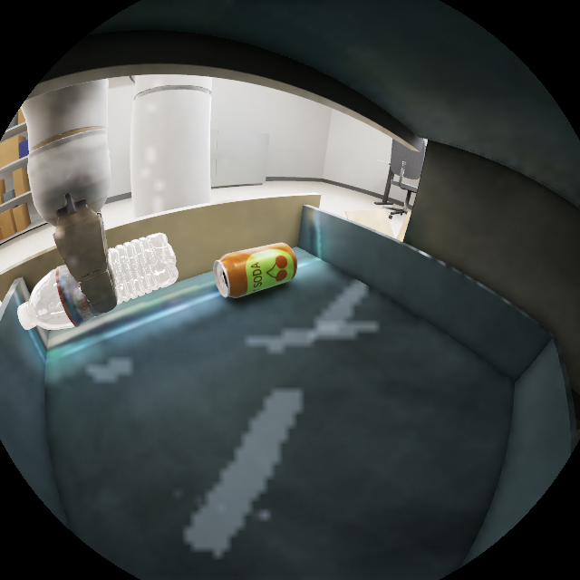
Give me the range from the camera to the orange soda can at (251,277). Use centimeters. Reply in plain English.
Maybe 30.1cm.
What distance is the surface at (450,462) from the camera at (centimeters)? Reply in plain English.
The camera is 13.6cm from the surface at (450,462).
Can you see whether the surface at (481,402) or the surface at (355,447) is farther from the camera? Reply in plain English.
Farther: the surface at (481,402)
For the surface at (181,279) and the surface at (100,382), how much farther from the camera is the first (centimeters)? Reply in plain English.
It's 18.0cm farther away.
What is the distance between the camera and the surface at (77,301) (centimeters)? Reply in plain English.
Depth: 14.5cm.
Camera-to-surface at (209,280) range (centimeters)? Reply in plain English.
36.2cm from the camera.
